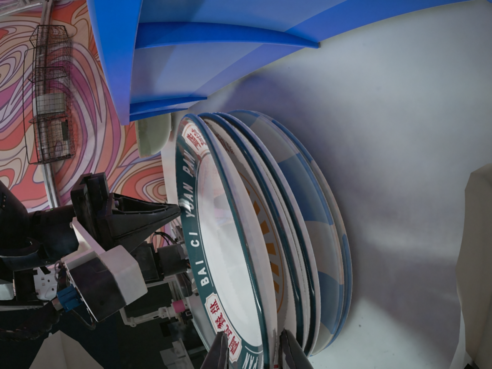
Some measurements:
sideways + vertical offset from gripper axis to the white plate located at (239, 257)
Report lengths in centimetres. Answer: 0.8 cm to the left / 0.7 cm up.
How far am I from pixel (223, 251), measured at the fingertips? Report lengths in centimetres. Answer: 8.9 cm.
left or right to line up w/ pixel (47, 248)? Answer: Left.
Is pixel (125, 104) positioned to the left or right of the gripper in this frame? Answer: Left.
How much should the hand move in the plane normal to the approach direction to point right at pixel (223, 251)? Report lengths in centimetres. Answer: 2.1 cm to the left / 1.2 cm down.
